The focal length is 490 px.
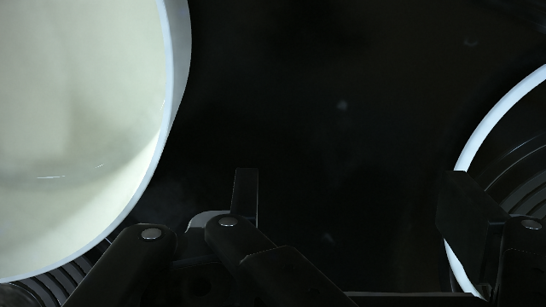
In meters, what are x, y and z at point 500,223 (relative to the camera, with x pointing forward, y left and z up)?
(0.133, -0.062, -0.019)

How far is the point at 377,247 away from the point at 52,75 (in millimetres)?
266

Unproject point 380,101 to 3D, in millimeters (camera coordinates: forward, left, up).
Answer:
(338, -74, 36)

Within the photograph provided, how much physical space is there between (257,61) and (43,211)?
0.170 metres

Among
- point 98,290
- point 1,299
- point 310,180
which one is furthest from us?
point 1,299

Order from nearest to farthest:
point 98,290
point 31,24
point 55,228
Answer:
1. point 98,290
2. point 55,228
3. point 31,24

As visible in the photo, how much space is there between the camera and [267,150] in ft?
1.160

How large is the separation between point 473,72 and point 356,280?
0.183m

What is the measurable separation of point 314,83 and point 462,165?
0.114 metres

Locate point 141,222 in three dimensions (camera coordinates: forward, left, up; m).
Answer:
(0.379, 0.103, -0.054)

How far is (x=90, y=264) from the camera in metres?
0.380

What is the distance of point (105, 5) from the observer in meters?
0.305

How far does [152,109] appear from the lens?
32.7 centimetres

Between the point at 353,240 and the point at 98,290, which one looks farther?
the point at 353,240

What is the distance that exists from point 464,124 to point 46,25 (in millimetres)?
288

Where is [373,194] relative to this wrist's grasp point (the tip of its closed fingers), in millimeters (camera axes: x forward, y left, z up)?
(188, -49, -17)

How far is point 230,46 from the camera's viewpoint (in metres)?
0.328

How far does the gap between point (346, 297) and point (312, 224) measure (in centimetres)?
28.8

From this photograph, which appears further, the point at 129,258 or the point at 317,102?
the point at 317,102

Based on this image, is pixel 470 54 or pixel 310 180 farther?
pixel 310 180

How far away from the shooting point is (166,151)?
1.171 ft

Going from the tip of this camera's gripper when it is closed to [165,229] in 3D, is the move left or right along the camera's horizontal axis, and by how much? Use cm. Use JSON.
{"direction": "left", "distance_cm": 5.2}

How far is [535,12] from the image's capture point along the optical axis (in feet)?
1.007

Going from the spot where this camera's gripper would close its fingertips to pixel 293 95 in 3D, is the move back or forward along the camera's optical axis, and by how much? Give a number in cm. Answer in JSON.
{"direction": "forward", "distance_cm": 16.4}

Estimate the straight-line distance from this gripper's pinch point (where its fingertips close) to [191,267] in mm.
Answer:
76

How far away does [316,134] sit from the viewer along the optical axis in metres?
0.348

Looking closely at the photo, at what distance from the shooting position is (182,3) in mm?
263
